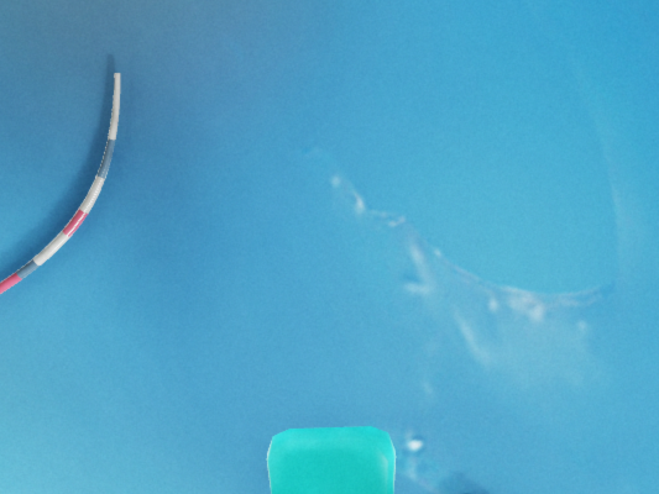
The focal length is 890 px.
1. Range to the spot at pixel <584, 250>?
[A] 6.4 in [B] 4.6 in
A
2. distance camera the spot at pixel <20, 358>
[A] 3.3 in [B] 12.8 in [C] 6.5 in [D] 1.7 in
C
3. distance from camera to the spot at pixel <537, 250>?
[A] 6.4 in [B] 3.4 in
A
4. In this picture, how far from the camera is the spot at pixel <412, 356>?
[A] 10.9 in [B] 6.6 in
B
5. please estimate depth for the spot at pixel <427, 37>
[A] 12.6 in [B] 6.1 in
B
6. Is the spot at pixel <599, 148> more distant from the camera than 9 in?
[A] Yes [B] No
B
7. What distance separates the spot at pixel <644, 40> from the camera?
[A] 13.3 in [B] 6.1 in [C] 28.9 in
B
